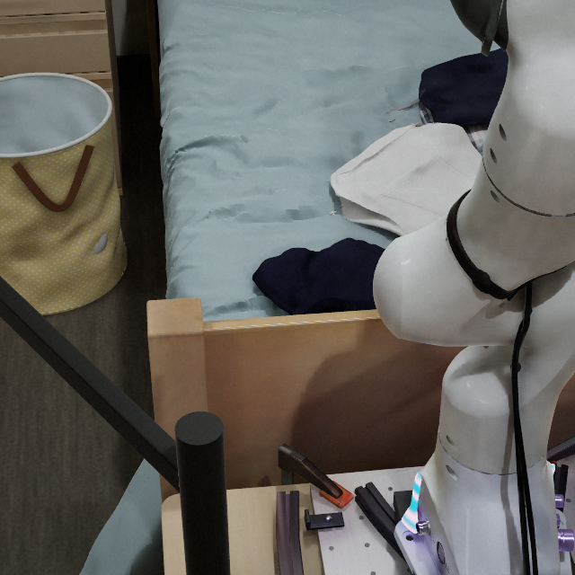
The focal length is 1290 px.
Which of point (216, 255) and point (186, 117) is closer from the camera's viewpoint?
point (216, 255)

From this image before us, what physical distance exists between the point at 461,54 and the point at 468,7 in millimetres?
1413

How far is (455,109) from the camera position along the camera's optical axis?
2117mm

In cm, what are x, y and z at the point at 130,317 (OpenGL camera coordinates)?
(-36.3, -7.0, -297.9)

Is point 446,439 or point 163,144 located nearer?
point 446,439

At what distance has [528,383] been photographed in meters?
1.198

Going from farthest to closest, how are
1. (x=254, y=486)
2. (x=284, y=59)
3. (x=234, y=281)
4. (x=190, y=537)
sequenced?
1. (x=284, y=59)
2. (x=234, y=281)
3. (x=254, y=486)
4. (x=190, y=537)

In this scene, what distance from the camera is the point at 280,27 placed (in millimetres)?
2411

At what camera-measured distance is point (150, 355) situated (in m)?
1.440

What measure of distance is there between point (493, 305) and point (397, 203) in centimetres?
80.8

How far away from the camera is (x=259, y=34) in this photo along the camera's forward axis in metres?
2.377

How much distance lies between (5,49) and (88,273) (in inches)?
23.02

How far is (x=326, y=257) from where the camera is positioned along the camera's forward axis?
1.798m

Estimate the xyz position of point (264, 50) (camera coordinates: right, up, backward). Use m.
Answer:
(-0.042, 0.430, -2.335)

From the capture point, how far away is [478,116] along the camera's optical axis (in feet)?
6.887

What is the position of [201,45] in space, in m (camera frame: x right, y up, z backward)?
(-0.155, 0.438, -2.329)

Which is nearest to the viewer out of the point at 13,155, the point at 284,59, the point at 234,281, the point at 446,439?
the point at 446,439

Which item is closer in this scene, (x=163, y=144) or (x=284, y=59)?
(x=163, y=144)

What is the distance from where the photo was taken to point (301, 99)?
7.260ft

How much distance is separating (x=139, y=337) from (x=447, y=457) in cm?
171.0

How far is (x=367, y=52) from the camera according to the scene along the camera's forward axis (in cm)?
234.2

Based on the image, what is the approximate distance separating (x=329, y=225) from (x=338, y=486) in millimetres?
545

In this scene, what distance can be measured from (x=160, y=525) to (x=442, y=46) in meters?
1.105
